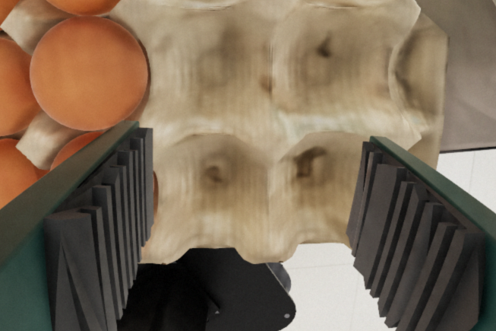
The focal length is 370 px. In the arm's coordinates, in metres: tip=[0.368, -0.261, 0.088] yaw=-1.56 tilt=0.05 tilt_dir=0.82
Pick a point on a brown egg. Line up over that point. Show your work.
Brown egg: pixel (92, 86)
Spot straight below the gripper: (248, 121)
Gap right in the picture ≈ -0.055 m
Gap up in the picture ≈ 0.015 m
Picture right, in the arm's axes = (cos(yaw), sin(yaw)) = (cos(-1.56), sin(-1.56)) = (0.011, -1.000)
Picture up, in the arm's axes = (-sin(yaw), cos(yaw)) = (1.000, 0.011)
Move = gap right · picture right + gap up · picture up = -0.055 · (0.011, -1.000) + 0.015 · (1.000, 0.011) = (0.014, 0.055) m
Goal = tip + move = (0.368, -0.261) + (0.014, 0.055) = (0.382, -0.206) m
Distance to move = √(0.014² + 0.055²) = 0.057 m
Already lined up (within 0.02 m)? 0.057 ≥ 0.02, so no
